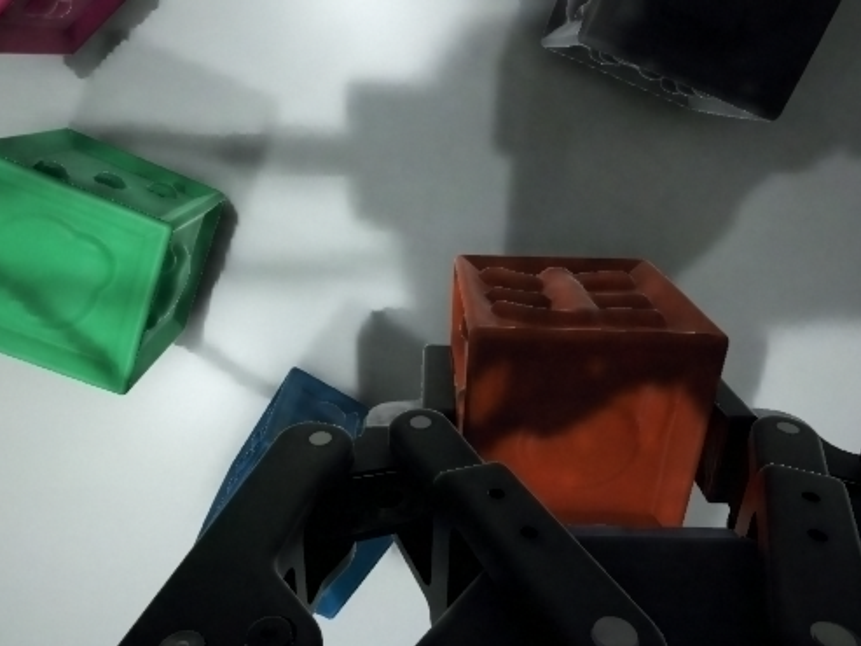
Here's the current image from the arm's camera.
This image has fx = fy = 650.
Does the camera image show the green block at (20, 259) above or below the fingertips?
Above
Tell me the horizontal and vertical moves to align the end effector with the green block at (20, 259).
Left 14.2cm, up 2.7cm
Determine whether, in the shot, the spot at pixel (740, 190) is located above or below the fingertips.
Above
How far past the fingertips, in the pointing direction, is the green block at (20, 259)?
Approximately 1.3cm
